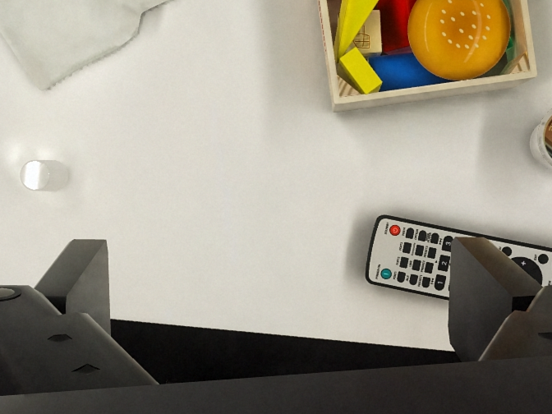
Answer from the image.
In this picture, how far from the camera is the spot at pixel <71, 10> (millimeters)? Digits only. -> 606
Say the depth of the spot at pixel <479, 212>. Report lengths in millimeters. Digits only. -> 596
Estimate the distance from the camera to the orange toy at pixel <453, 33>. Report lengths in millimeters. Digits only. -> 539
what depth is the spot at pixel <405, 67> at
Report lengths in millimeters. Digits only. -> 564
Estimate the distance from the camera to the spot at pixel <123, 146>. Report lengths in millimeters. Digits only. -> 609
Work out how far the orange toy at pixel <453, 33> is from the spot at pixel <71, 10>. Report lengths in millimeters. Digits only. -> 277
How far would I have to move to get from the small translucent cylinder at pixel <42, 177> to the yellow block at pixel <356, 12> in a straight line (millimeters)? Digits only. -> 244
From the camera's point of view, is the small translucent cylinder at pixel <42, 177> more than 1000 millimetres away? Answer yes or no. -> No.
